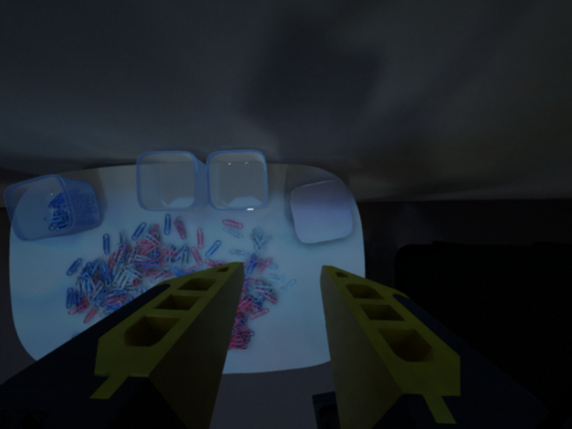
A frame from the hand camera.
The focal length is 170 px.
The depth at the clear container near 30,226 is 22.3 cm.
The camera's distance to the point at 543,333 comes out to 42.2 cm.
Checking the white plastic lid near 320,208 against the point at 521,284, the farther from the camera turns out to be the point at 521,284.
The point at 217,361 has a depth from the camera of 6.7 cm.
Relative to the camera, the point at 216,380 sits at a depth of 6.7 cm.
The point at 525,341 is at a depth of 42.2 cm.
